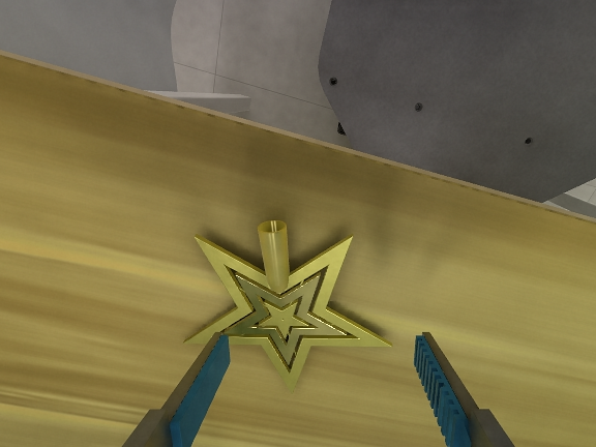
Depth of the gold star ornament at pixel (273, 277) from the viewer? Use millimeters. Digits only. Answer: 174
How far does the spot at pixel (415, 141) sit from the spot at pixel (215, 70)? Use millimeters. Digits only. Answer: 618
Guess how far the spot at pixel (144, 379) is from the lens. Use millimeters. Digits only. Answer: 241
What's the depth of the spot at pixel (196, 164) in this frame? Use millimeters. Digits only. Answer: 169
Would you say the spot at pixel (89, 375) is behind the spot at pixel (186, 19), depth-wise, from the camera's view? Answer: no
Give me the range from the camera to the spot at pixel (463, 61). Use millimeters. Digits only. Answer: 415
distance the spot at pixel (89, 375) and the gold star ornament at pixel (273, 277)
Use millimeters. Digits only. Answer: 180
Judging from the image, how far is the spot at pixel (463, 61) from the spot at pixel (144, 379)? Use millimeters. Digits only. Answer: 542
